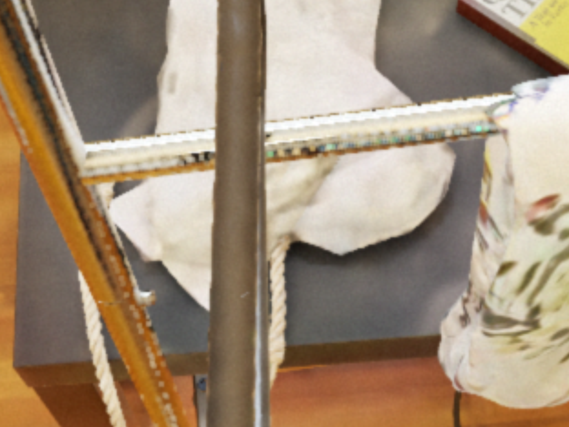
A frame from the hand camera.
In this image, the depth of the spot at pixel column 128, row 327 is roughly 23.5 inches.
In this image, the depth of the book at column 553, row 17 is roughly 38.1 inches.
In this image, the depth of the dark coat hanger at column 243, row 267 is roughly 6.3 inches.
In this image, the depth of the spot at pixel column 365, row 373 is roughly 52.1 inches.
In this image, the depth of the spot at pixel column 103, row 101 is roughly 38.2 inches.
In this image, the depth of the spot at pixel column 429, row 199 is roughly 34.7 inches.
